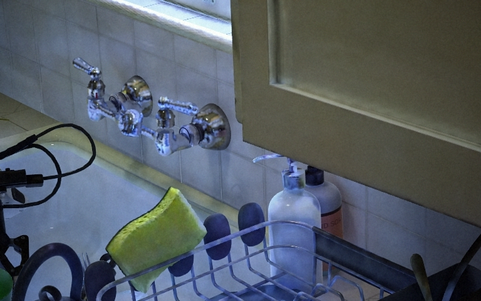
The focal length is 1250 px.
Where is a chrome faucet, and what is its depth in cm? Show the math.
Pixel: (214, 121)
Edges: (142, 134), (229, 125)
Apparent size = √((229 − 142)² + (134 − 125)²) = 87 px
Actual size ≈ 13.4 cm
Distance = focal length × actual size / apparent size = 1250 × 13.4 / 87 = 192.5 cm
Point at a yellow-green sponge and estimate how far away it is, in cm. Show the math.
Pixel: (171, 218)
Edges: (120, 270), (192, 208)
Apparent size = √((192 − 120)² + (270 − 208)²) = 95 px
Actual size ≈ 11.7 cm
Distance = focal length × actual size / apparent size = 1250 × 11.7 / 95 = 153.9 cm
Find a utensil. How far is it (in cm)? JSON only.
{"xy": [416, 262], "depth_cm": 136.1}
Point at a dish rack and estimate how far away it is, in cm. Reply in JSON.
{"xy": [336, 250], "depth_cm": 157.7}
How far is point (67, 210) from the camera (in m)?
2.30
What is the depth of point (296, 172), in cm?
163.7
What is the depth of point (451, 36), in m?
1.06
